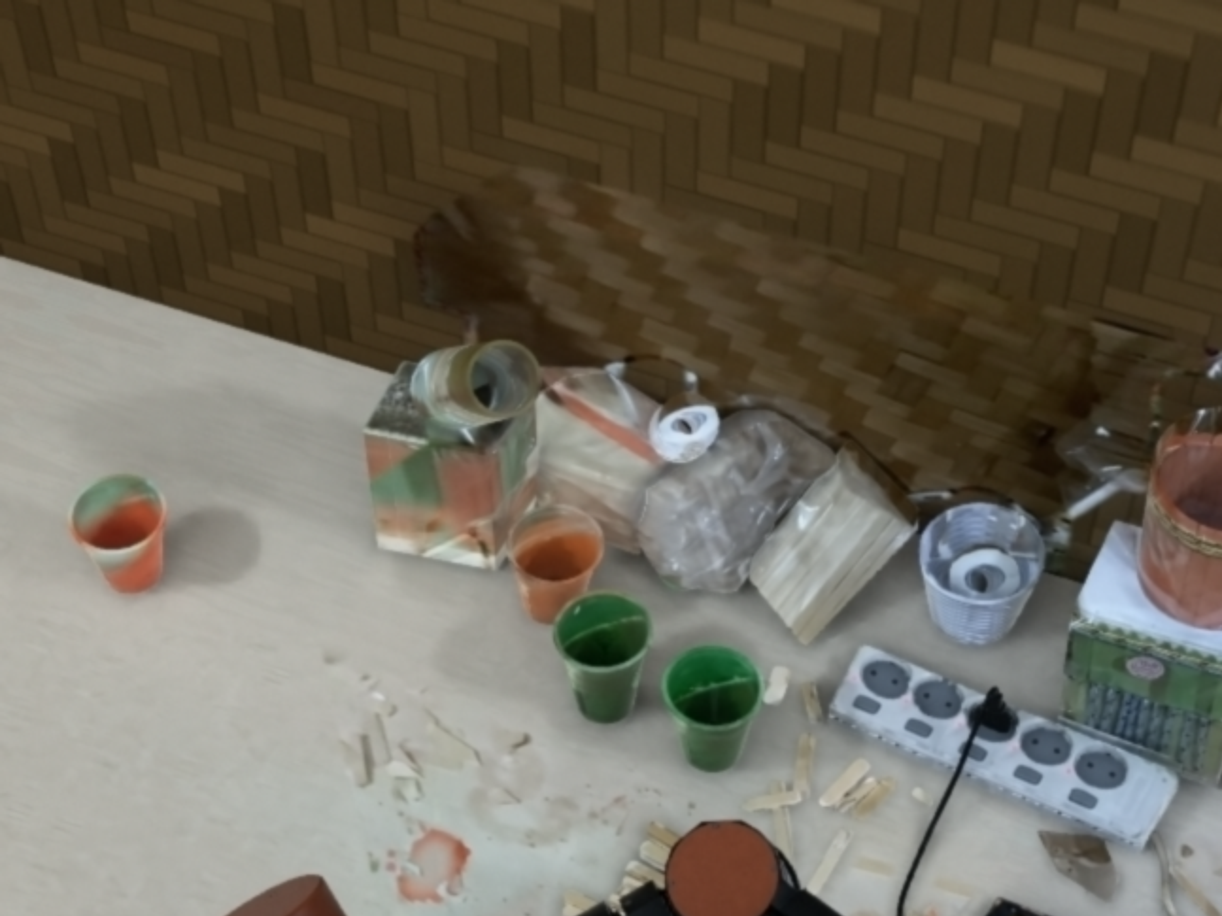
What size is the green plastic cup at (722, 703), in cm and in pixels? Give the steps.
Physical span ≈ 6.7 cm
Edges: (674, 721), (764, 689)
Span in the image = √((764 − 674)² + (721 − 689)²) = 96 px
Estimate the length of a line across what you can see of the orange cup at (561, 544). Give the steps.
Physical span ≈ 7.4 cm
Edges: (519, 587), (591, 515)
Span in the image = √((591 − 519)² + (587 − 515)²) = 102 px
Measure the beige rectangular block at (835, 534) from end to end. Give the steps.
Physical span ≈ 12.7 cm
Edges: (770, 604), (889, 478)
Span in the image = √((889 − 770)² + (604 − 478)²) = 173 px
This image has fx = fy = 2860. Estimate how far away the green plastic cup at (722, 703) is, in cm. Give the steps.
Depth = focal length × physical span / span in the image = 2860 × 6.7 / 96 = 199.6 cm
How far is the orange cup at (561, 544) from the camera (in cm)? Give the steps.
Depth = focal length × physical span / span in the image = 2860 × 7.4 / 102 = 207.5 cm
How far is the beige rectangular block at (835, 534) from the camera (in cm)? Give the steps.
Depth = focal length × physical span / span in the image = 2860 × 12.7 / 173 = 210.0 cm
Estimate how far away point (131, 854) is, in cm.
201.3
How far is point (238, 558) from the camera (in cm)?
216.0
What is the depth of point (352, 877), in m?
2.00
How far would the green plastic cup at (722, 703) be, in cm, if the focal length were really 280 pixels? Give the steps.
Depth = focal length × physical span / span in the image = 280 × 6.7 / 96 = 19.5 cm
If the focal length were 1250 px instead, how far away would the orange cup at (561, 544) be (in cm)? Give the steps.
Depth = focal length × physical span / span in the image = 1250 × 7.4 / 102 = 90.7 cm
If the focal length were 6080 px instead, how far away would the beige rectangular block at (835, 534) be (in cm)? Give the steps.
Depth = focal length × physical span / span in the image = 6080 × 12.7 / 173 = 446.3 cm
